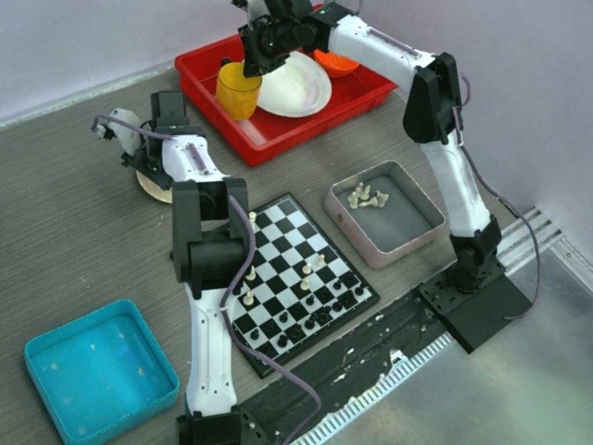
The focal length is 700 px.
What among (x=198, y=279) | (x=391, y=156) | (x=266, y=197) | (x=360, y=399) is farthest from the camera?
(x=391, y=156)

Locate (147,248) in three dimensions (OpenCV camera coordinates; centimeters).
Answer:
(-27.3, 4.7, 129.1)

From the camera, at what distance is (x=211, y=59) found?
1538mm

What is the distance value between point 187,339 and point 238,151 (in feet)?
1.42

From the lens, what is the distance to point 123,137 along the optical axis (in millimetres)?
1183

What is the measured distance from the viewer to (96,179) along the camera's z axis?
1.35 m

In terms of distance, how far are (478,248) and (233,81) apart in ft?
1.98

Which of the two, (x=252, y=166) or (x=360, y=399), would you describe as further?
(x=252, y=166)

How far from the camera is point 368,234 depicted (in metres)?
1.42

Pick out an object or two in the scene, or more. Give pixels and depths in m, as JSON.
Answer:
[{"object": "blue tray", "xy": [119, 361], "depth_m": 1.154}, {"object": "yellow mug", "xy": [229, 95], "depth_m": 1.392}]

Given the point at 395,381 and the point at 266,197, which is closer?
the point at 395,381

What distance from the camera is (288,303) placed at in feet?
4.16

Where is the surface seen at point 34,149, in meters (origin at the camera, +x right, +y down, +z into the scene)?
(-0.506, -0.140, 1.359)

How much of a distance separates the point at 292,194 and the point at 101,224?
0.39m

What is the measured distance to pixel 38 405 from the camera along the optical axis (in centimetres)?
108.9

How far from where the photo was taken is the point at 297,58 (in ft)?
5.29

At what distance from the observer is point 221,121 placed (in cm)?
145.4

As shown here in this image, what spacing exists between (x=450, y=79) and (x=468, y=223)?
25.8 centimetres
